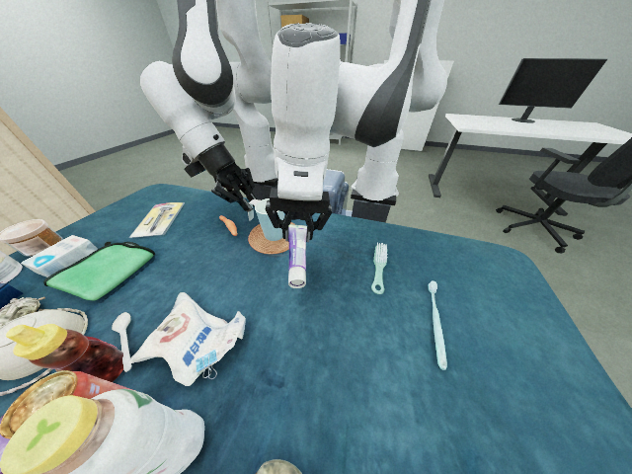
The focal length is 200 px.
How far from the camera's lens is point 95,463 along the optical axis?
149 millimetres

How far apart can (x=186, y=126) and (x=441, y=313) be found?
2.280ft

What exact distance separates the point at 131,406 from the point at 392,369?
1.173ft

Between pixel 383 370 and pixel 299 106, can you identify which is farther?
pixel 383 370

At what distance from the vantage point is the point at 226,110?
1.521 ft

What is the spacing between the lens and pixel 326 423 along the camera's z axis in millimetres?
296

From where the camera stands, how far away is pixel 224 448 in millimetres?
276

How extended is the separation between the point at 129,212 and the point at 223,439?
2.530 ft

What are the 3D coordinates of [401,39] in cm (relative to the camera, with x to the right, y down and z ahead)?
(11.3, -26.1, 25.8)

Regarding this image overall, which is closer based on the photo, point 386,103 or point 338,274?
point 386,103

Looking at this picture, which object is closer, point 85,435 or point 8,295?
point 85,435

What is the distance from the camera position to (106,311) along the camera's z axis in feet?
1.390

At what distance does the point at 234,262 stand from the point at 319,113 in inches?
16.79

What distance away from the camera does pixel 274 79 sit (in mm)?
232

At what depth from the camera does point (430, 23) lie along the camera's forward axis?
43.8cm

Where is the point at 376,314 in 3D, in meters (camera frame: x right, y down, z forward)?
(0.132, 0.168, 0.423)

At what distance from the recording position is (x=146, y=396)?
201mm
